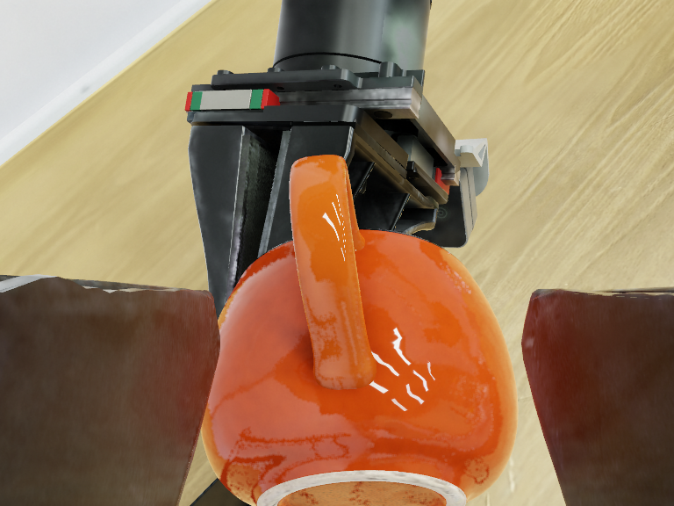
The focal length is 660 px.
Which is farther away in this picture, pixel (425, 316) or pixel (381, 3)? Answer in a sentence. Pixel (381, 3) is the more distant one.
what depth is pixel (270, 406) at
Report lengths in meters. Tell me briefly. Depth: 0.143 m.
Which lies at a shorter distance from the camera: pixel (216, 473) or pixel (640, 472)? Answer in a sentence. It looks like pixel (640, 472) is nearer.
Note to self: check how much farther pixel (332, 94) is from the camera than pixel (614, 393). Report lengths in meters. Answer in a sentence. That's about 0.138 m.
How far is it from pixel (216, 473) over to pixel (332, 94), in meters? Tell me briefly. Around 0.114 m, point to point.
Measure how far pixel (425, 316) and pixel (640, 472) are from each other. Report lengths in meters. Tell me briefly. Somewhere around 0.089 m.
